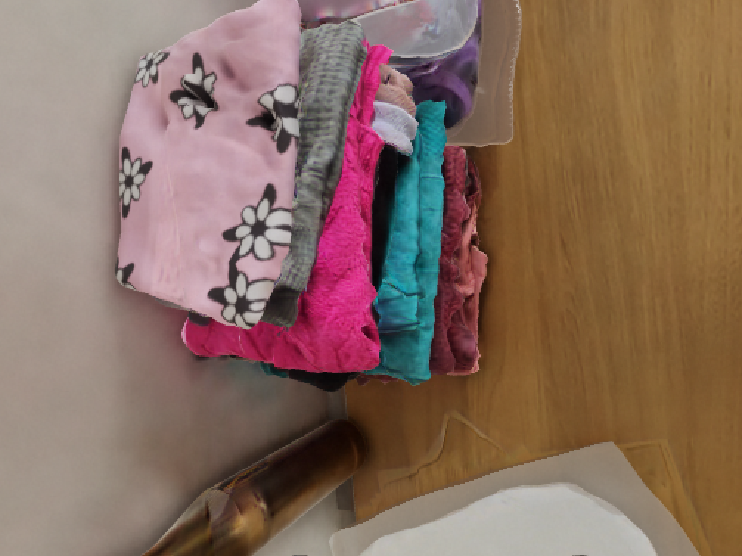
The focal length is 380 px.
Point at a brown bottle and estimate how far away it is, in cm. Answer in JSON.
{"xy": [205, 539], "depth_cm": 24.3}
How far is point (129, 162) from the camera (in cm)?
23.6
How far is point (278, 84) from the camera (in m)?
0.197
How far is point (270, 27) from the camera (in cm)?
20.3
